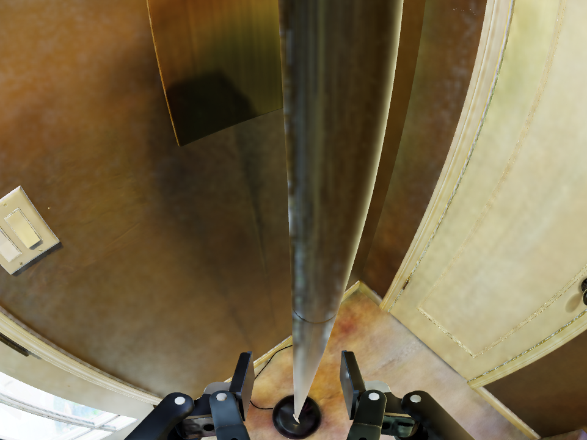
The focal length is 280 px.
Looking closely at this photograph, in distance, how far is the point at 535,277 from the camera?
629 mm

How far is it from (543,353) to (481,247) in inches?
20.36

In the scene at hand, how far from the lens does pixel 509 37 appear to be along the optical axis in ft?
1.335

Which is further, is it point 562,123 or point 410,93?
point 410,93

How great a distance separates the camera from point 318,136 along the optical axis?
34 mm

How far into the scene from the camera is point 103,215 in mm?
357

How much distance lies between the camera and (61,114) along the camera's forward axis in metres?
0.237

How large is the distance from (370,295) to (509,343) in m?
0.804

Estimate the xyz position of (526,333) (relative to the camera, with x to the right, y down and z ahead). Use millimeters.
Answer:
(865, 426, 704)

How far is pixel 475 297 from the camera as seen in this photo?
0.879 m

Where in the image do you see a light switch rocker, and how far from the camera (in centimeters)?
[20,225], 25.2 centimeters

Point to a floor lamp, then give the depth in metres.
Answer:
[352,113], 0.031 metres

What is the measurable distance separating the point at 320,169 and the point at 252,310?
884 millimetres

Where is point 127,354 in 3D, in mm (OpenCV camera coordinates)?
(-431, 352, 567)

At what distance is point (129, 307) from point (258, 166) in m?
0.405

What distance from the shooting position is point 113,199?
14.02 inches

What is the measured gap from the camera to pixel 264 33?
34.6cm

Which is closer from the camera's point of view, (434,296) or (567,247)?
(567,247)

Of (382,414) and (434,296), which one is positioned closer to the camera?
(382,414)
